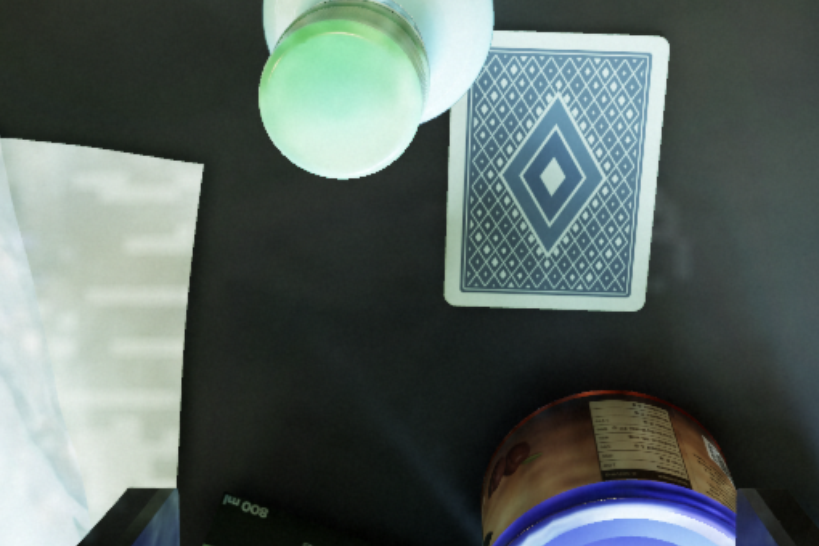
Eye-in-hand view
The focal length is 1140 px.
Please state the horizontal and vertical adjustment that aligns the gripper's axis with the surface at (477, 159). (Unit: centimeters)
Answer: right by 0.4 centimeters, up by 4.7 centimeters
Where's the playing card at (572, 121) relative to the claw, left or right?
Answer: right
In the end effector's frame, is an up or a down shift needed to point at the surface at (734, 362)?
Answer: down
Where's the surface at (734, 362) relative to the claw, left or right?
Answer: right
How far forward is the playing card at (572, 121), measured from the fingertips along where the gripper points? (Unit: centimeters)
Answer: 16.0 centimeters
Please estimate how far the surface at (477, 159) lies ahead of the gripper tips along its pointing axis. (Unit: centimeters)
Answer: 16.3 centimeters
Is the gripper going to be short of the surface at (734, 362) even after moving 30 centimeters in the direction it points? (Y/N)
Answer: N
